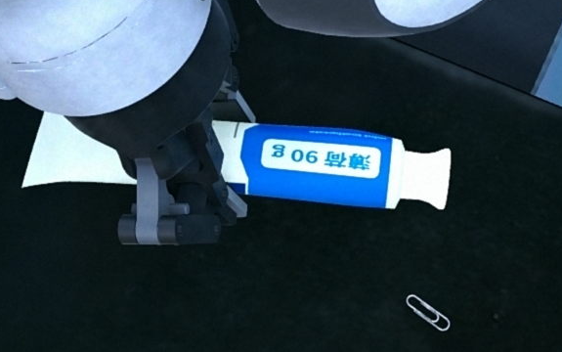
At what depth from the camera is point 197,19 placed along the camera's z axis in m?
0.43

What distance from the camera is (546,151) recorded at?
693 mm

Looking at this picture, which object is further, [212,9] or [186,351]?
[186,351]

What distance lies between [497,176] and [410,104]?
63mm

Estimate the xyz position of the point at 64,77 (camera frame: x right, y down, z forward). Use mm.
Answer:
(-70, -32, 411)

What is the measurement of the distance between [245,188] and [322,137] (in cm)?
4.3

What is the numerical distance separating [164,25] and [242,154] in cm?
17.1

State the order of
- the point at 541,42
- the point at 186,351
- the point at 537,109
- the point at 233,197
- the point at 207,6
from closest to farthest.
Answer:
the point at 207,6 → the point at 233,197 → the point at 186,351 → the point at 537,109 → the point at 541,42

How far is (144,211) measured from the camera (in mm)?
505

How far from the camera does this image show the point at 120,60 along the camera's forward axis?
41.2 cm

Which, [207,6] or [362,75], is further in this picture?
[362,75]

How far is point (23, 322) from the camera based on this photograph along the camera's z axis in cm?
66.5

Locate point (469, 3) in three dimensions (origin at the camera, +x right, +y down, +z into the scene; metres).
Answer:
(0.050, -0.046, 0.332)

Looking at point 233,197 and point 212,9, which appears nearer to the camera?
point 212,9

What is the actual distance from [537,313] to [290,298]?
5.11 inches

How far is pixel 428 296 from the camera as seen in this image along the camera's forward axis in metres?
0.67

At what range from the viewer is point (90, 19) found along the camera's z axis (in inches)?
15.31

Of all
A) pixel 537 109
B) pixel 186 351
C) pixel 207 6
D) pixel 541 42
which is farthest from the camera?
pixel 541 42

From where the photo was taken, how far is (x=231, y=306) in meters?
0.67

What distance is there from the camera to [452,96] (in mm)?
704

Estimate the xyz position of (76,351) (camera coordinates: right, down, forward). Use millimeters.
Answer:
(-106, 91, 659)

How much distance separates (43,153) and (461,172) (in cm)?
23.2

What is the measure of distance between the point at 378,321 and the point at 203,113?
19.9 centimetres
